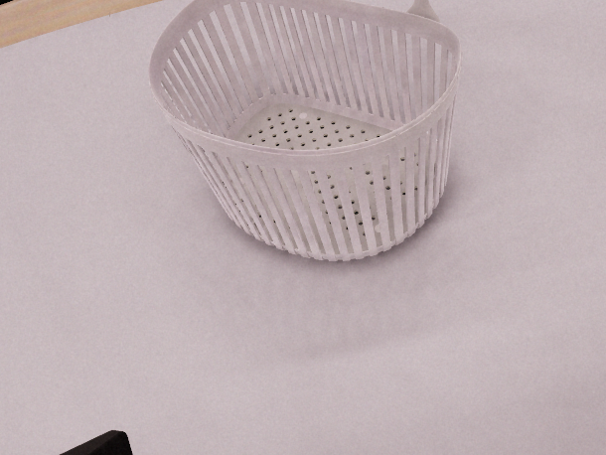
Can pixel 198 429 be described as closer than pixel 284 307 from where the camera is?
Yes

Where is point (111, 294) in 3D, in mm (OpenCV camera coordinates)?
(-104, 35, 329)

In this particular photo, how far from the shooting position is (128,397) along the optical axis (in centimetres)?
29.8

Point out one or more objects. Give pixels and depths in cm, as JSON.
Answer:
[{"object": "white slatted basket", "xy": [291, 182], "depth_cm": 24.8}]

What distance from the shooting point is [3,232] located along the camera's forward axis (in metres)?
0.367

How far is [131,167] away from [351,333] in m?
0.171

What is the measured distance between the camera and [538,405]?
10.05 inches

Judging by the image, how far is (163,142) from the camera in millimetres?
374

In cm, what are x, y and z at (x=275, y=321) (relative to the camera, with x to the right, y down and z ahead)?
(-1.4, 4.5, 30.2)

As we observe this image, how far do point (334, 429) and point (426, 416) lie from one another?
0.041 metres

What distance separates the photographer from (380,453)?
261 millimetres

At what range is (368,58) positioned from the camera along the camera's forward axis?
0.298 metres

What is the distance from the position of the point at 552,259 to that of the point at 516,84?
0.115m

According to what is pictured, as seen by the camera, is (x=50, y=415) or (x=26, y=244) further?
(x=26, y=244)

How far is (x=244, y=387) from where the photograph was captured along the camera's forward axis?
28.9 cm

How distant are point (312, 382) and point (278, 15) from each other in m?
0.178

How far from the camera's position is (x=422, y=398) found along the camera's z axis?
0.269 meters
